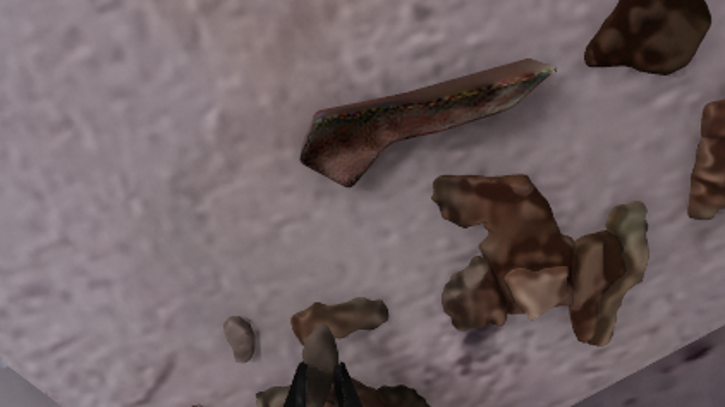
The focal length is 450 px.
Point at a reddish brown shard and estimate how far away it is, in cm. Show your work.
Position in the image: (358, 146)
Opposite edges: (300, 157), (518, 102)
Apparent size = sqrt((518 - 300)**2 + (157 - 102)**2) = 225 px
True size ~ 5.7 cm
Distance = focal length * true size / apparent size = 450 * 5.7 / 225 = 11.4 cm
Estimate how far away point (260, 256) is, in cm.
14.3
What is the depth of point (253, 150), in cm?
13.1
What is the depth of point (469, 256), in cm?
14.3
